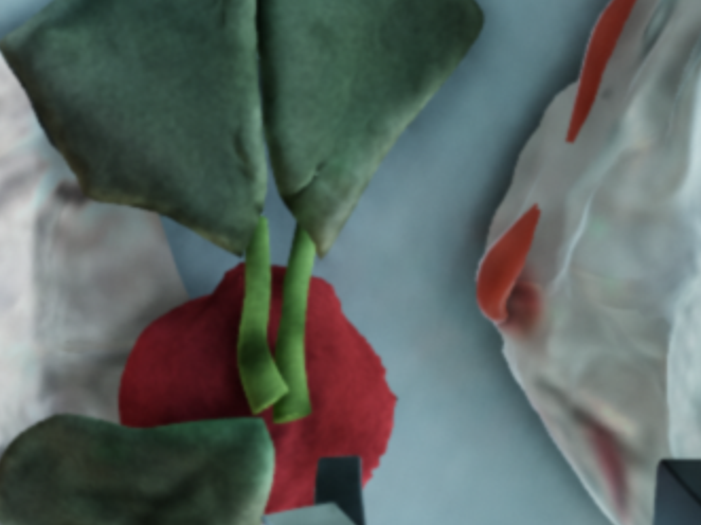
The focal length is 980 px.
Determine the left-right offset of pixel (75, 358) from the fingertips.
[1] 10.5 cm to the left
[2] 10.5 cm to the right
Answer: 1
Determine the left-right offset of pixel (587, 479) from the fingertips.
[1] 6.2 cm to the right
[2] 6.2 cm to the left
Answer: 1
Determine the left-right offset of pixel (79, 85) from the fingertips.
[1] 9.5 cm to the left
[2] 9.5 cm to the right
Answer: 1
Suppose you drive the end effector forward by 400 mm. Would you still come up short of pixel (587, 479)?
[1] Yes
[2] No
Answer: 2
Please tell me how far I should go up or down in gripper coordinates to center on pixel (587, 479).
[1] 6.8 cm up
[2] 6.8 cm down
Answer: 2
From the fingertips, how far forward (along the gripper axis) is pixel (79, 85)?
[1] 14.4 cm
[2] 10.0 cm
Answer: 2
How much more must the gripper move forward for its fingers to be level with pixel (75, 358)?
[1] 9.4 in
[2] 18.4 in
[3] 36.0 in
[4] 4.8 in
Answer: 4
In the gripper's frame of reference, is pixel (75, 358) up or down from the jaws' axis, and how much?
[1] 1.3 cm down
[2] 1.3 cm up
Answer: 1
